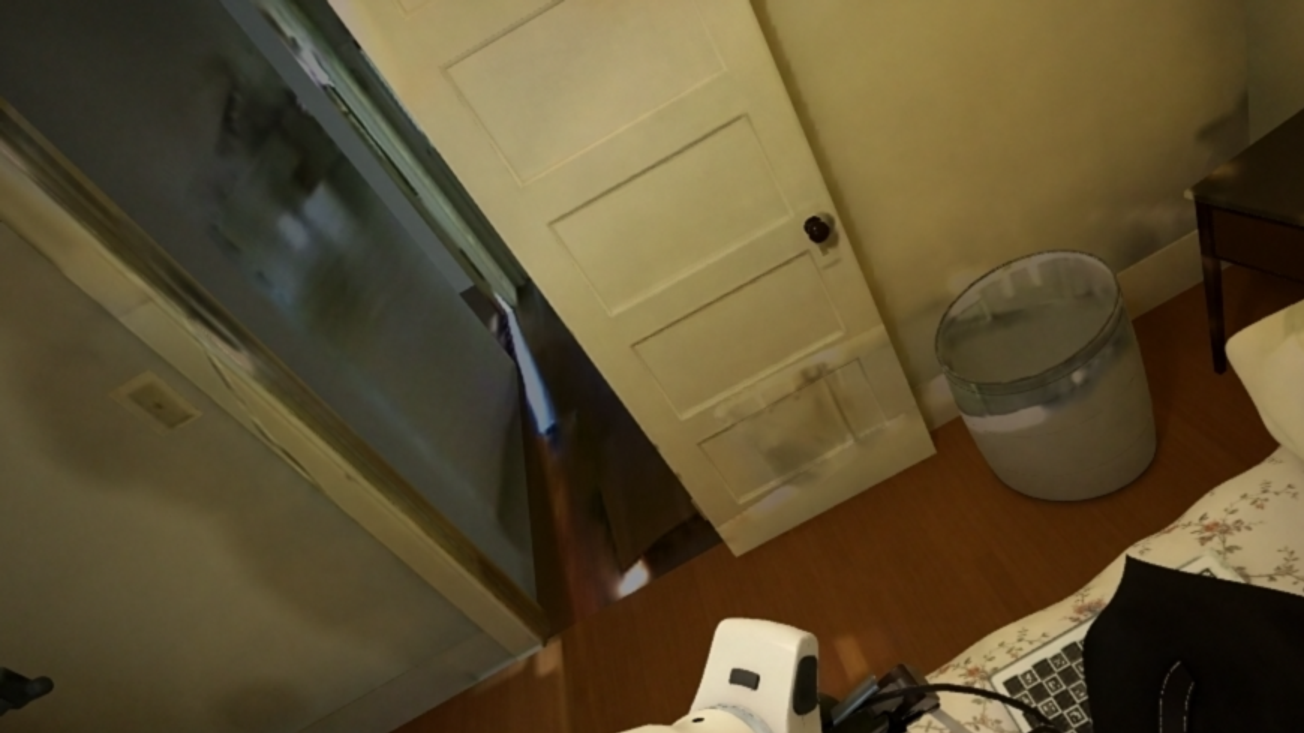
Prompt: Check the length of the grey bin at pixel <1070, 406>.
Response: 0.65 m

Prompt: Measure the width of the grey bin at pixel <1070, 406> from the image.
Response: 0.44 m

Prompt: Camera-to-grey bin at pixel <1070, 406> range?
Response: 1.74 m

